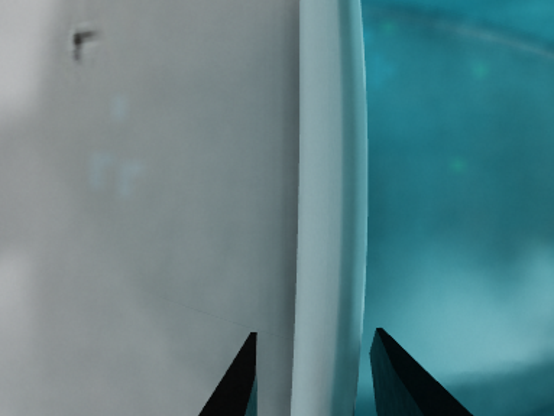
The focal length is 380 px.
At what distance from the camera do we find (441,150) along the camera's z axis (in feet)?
0.54

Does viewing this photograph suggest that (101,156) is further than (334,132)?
Yes

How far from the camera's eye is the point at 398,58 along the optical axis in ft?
0.54

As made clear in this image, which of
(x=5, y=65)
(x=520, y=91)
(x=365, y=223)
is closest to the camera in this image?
(x=365, y=223)

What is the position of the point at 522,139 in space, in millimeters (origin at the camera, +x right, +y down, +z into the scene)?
(132, -35, 170)

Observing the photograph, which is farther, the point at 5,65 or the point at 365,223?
the point at 5,65

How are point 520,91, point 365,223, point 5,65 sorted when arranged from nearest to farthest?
point 365,223, point 5,65, point 520,91

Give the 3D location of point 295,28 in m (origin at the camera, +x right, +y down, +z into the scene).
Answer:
(0.009, -0.083, 0.160)

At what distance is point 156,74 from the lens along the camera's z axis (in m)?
0.15

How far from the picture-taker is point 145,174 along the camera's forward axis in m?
0.15

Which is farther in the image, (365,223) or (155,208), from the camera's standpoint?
(155,208)

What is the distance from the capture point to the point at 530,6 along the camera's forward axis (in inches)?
5.50

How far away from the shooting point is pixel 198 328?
15.4 cm

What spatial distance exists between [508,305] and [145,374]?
0.592 ft

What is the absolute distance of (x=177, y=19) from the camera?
0.15m

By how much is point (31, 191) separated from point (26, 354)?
7.9 cm

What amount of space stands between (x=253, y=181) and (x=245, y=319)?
59 mm

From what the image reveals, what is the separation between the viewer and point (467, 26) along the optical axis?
0.539 feet

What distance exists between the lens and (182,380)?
15.3 centimetres

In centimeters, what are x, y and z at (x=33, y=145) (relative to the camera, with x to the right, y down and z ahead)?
(-11.1, -2.7, 14.7)

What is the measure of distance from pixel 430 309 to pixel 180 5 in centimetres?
18.4

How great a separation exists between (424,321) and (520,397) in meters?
0.09

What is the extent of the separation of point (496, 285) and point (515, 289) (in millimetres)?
14
